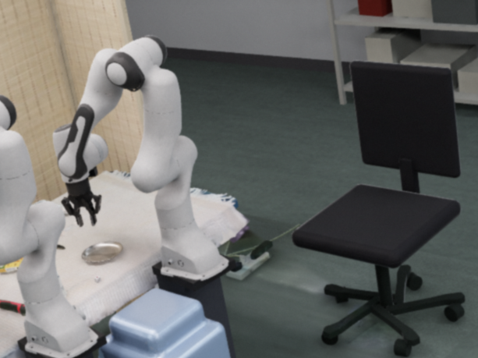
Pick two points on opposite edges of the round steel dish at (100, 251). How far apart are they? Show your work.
Real size ≈ 13.7 cm
Edge pixels: (82, 258), (122, 245)
Size in pixels = √((122 - 82)² + (258 - 245)²) = 42 px
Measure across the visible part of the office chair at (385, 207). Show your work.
Real size ≈ 52.9 cm
Edge pixels: (321, 210), (460, 205)
Size in pixels = √((460 - 321)² + (210 - 205)²) = 139 px
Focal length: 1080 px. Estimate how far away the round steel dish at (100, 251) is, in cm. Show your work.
Distance from the camera = focal length · real size / size in pixels = 1080 · 13.7 / 42 = 352.3 cm
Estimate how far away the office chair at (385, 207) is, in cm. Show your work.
Distance from the camera = focal length · real size / size in pixels = 1080 · 52.9 / 139 = 411.0 cm
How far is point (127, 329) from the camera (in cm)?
305.0
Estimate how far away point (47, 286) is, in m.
2.98
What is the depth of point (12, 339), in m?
3.15
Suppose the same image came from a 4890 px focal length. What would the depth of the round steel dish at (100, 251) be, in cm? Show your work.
Distance from the camera = focal length · real size / size in pixels = 4890 · 13.7 / 42 = 1595.1 cm
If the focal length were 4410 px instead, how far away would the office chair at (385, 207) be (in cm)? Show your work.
Distance from the camera = focal length · real size / size in pixels = 4410 · 52.9 / 139 = 1678.3 cm
